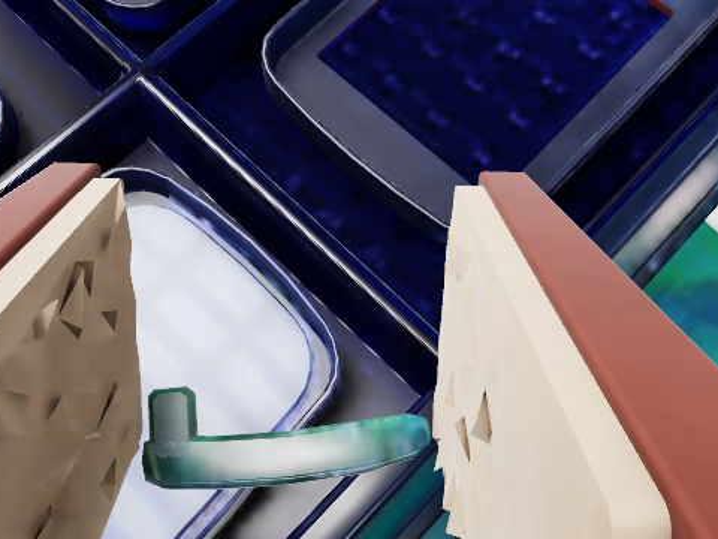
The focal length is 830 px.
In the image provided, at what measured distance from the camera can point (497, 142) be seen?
13.6 cm

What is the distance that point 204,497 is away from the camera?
0.369 feet

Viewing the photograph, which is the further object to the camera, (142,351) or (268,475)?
(142,351)

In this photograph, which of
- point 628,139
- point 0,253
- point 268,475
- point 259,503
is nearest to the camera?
point 0,253

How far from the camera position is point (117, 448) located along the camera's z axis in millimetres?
60

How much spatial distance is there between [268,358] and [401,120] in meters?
0.046

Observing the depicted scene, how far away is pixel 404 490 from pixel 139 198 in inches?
2.38

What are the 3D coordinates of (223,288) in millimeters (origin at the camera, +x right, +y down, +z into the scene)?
(-20, 3, 122)

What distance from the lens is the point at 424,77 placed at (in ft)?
0.457

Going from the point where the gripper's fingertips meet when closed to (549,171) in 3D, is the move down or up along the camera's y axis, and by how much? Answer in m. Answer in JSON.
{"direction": "up", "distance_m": 0.019}

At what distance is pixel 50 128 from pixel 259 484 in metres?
0.089

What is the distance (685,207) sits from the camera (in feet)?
0.433

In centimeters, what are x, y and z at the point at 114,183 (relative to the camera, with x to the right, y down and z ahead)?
(-1.8, -0.6, 5.9)

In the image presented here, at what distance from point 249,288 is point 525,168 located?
48 millimetres

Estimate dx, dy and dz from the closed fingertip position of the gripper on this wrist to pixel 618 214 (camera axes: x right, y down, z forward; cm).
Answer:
(4.2, -1.1, 5.2)

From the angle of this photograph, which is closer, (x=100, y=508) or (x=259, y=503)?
(x=100, y=508)

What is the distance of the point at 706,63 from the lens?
0.466 feet

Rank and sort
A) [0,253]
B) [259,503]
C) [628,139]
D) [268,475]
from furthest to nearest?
[628,139] > [259,503] > [268,475] > [0,253]

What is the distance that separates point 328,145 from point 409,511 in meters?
0.056

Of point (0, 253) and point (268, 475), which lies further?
point (268, 475)

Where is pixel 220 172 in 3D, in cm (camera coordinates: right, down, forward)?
(-2.0, -1.4, 12.2)

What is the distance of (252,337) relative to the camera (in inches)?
4.72

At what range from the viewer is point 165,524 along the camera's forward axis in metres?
0.111

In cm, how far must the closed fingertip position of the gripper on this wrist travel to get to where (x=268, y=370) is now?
5.4

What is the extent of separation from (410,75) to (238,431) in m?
0.066

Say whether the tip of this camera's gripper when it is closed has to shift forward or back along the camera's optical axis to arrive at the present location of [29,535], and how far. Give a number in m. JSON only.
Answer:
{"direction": "back", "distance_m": 0.023}

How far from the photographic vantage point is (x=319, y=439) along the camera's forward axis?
0.068 meters
